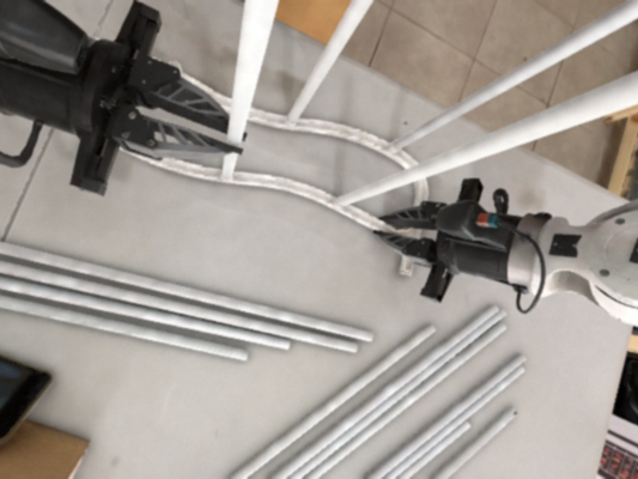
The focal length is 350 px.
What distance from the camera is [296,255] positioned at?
45.4 cm

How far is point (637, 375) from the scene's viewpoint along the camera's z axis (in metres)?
1.15

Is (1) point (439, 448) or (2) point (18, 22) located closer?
(2) point (18, 22)

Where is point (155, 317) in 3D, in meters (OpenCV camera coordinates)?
(-0.188, 0.089, 0.390)

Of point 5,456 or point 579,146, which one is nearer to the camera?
point 5,456

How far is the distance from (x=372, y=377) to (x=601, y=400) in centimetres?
40.5

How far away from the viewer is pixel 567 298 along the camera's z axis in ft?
1.90

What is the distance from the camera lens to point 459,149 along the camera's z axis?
23.1cm

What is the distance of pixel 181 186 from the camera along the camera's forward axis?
41.5 centimetres

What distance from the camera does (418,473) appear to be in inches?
19.48

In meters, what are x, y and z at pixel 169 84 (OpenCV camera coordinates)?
(-0.116, -0.120, 0.265)

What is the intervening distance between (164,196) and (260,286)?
15.9 centimetres

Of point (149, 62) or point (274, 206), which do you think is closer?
point (149, 62)

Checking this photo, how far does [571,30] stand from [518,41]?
0.923 ft

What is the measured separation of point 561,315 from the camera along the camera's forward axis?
1.889ft

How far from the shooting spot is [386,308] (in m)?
0.49

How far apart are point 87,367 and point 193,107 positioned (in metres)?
0.31

